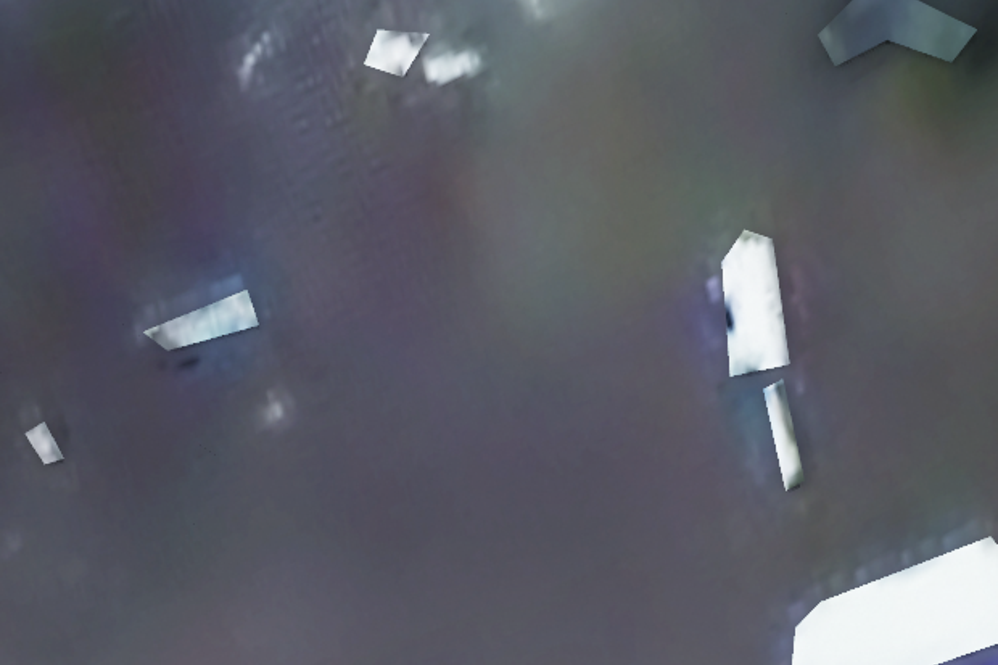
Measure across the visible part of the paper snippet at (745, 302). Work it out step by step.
True size ≈ 3.0 cm
Endpoints: (726, 305), (780, 297)
Size in the image = sqrt((780 - 726)^2 + (305 - 297)^2) = 55 px
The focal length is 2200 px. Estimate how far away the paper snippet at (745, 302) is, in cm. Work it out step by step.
Distance = focal length * true size / size in the image = 2200 * 3.0 / 55 = 120.0 cm
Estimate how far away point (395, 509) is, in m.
1.161
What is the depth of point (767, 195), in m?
1.244
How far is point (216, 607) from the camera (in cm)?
114.4
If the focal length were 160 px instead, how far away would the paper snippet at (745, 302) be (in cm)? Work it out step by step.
Distance = focal length * true size / size in the image = 160 * 3.0 / 55 = 8.7 cm
